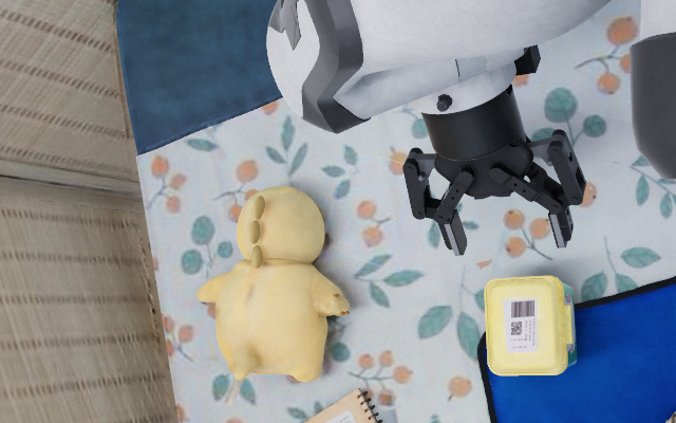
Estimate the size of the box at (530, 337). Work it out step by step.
True size ≈ 8.8 cm
Edges: (528, 277), (532, 375)
Size in the image = sqrt((532 - 528)^2 + (375 - 277)^2) = 98 px
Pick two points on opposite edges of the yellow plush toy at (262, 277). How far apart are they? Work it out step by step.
True size ≈ 18.1 cm
Edges: (241, 210), (294, 376)
Size in the image = sqrt((294 - 241)^2 + (376 - 210)^2) = 174 px
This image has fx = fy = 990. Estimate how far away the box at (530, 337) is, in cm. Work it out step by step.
Distance = focal length * true size / size in the image = 990 * 8.8 / 98 = 88.9 cm
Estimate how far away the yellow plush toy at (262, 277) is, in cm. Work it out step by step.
Distance = focal length * true size / size in the image = 990 * 18.1 / 174 = 103.0 cm
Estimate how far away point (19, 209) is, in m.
1.373
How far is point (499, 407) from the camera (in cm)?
97.5
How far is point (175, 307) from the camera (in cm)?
116.6
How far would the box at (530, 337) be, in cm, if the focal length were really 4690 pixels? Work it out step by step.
Distance = focal length * true size / size in the image = 4690 * 8.8 / 98 = 421.1 cm
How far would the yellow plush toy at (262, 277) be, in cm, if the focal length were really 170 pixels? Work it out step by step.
Distance = focal length * true size / size in the image = 170 * 18.1 / 174 = 17.7 cm
